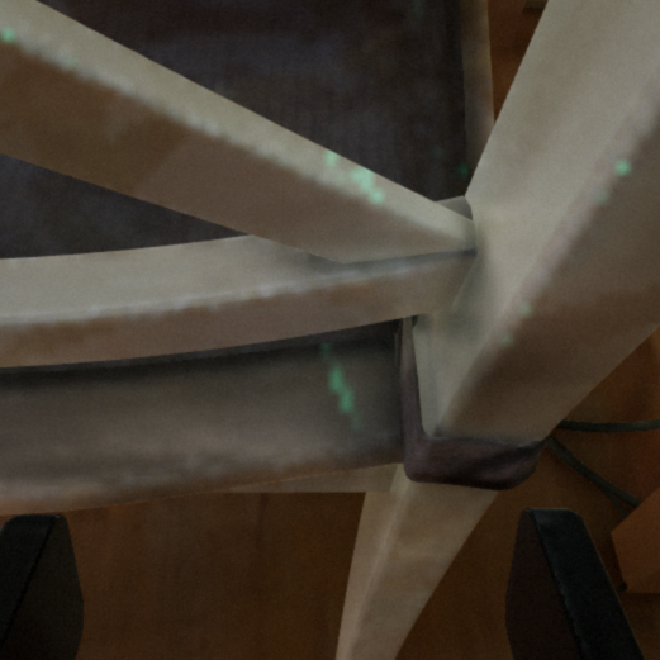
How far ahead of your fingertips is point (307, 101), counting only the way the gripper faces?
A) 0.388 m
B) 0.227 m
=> B
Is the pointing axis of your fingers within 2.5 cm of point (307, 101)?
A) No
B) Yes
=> B
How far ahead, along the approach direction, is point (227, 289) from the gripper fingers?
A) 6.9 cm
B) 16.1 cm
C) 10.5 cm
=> A
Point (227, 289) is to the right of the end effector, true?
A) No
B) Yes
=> A
